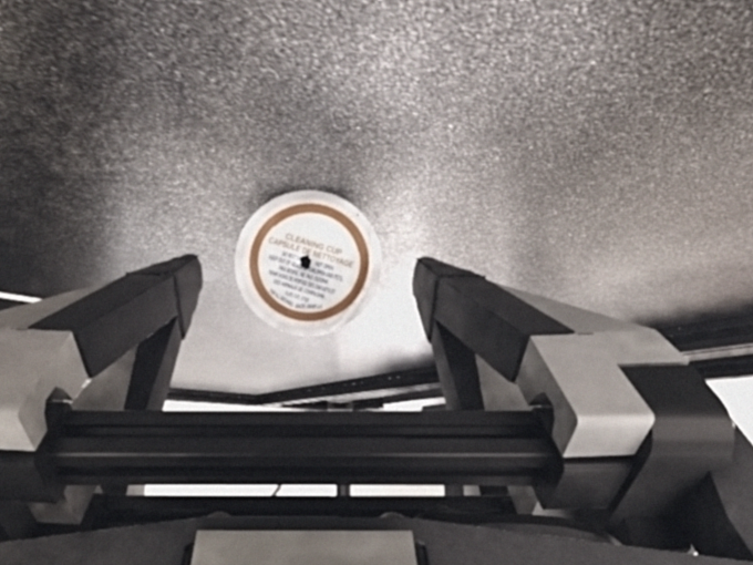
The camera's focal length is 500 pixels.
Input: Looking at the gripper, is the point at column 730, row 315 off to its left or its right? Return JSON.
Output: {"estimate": "right"}
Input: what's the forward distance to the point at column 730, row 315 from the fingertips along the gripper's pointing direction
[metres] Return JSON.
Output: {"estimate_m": 0.113}
